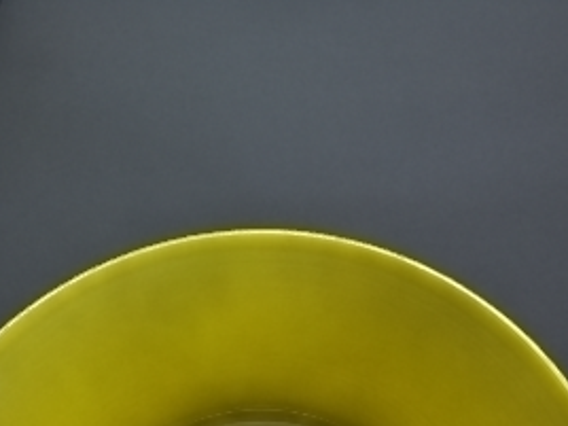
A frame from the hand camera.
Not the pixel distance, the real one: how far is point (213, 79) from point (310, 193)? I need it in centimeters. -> About 8.9cm.
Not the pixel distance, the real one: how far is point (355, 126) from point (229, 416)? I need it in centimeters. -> About 16.0cm.
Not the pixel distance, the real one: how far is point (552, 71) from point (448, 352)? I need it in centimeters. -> About 21.6cm.
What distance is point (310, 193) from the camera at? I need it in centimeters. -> About 33.8cm.
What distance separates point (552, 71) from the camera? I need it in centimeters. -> About 39.4cm.
